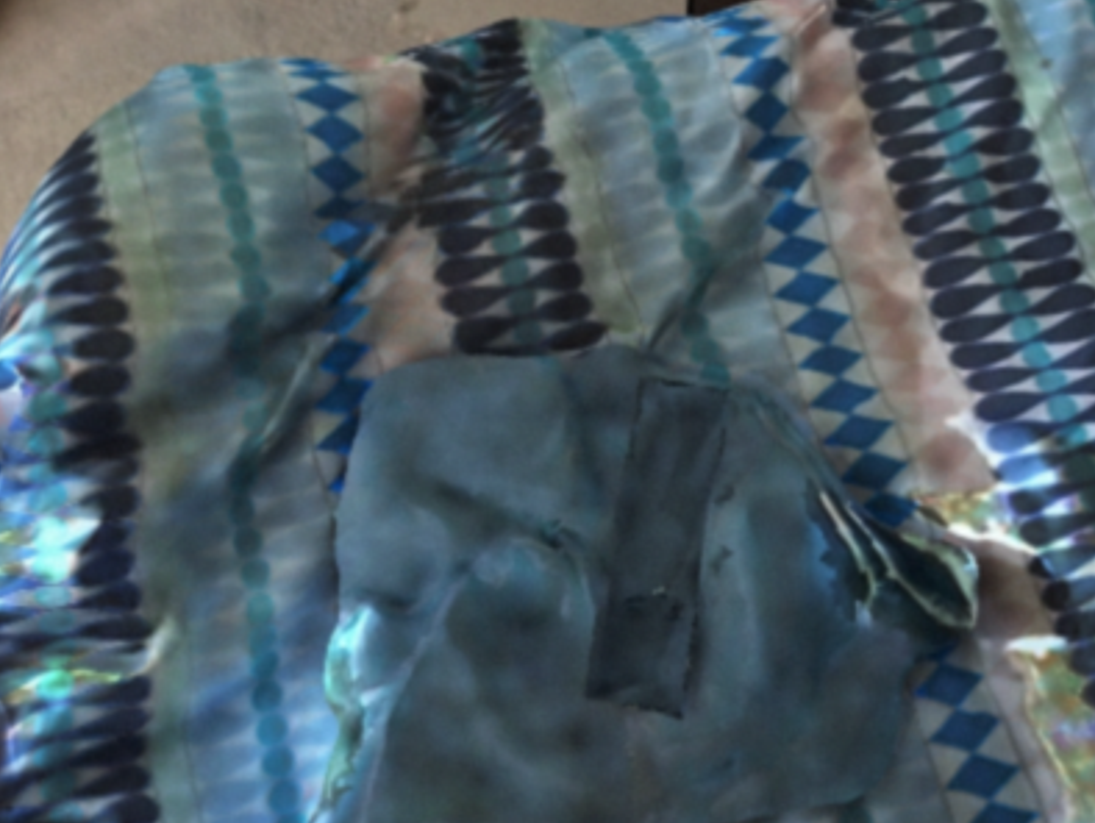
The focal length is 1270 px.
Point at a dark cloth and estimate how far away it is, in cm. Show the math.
Pixel: (635, 560)
Opposite edges: (339, 604), (975, 587)
Apparent span = √((975 − 339)² + (604 − 587)²) = 636 px
Actual span ≈ 34.1 cm
Distance = focal length × actual span / apparent span = 1270 × 34.1 / 636 = 68.1 cm
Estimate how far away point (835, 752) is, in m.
0.67
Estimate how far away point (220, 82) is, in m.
0.75
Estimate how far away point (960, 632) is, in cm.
66.5
